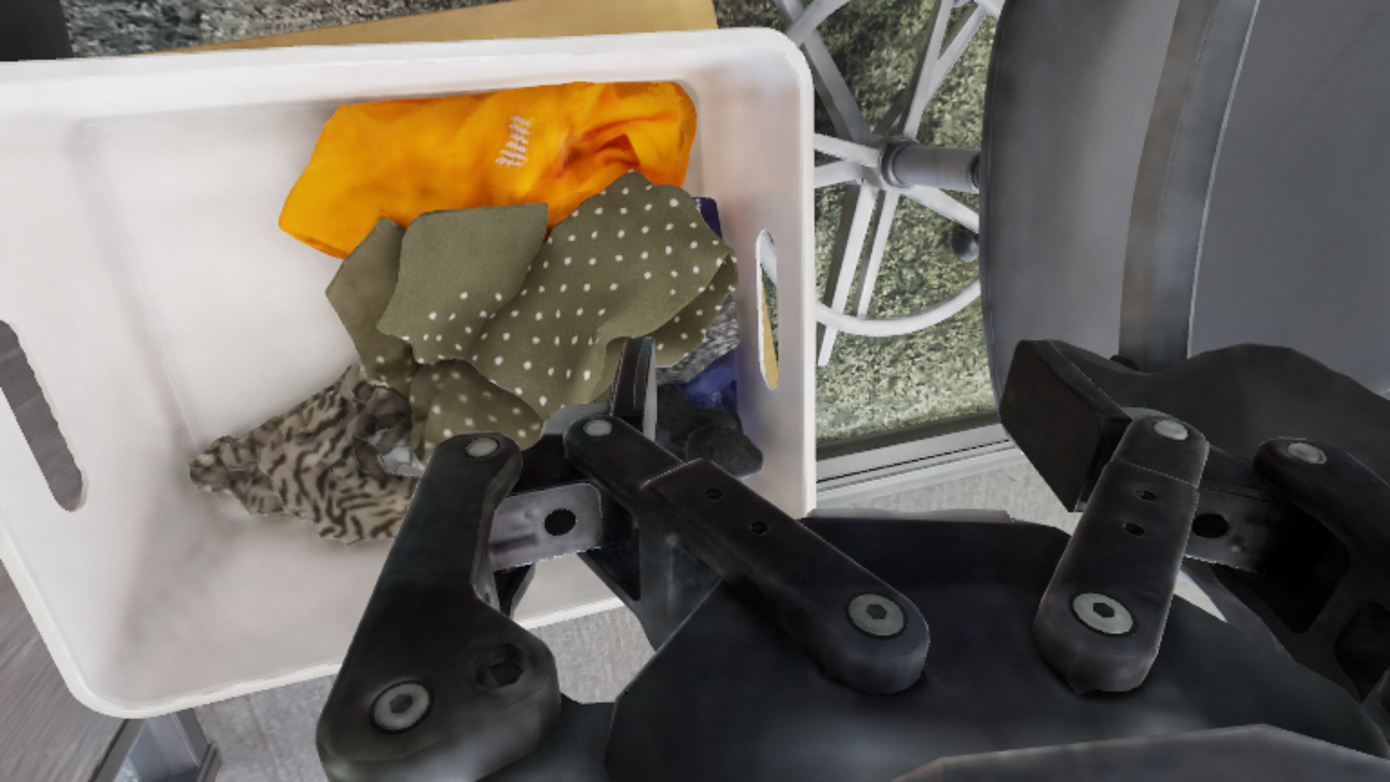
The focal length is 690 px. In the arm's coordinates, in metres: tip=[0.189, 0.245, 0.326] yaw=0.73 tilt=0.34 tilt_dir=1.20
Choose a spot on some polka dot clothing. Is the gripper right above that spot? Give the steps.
Polka dot clothing: pixel (466, 303)
Spot straight below the gripper: (622, 228)
Error right in the picture ≈ -0.087 m
Error up in the picture ≈ -0.040 m
Picture right, in the arm's axes = (cos(yaw), sin(yaw)) = (cos(0.73), sin(0.73)) = (0.745, 0.667)
Picture up, in the arm's axes = (-sin(yaw), cos(yaw)) = (-0.667, 0.745)
Move = error right · picture right + error up · picture up = -0.087 · (0.745, 0.667) + (-0.040) · (-0.667, 0.745) = (-0.038, -0.088) m
New position = tip + move = (0.189, 0.245) + (-0.038, -0.088) = (0.151, 0.157) m
Length of the move = √((-0.038)² + (-0.088)²) = 0.096 m
Lined up (within 0.02 m)? 0.096 ≥ 0.02, so no
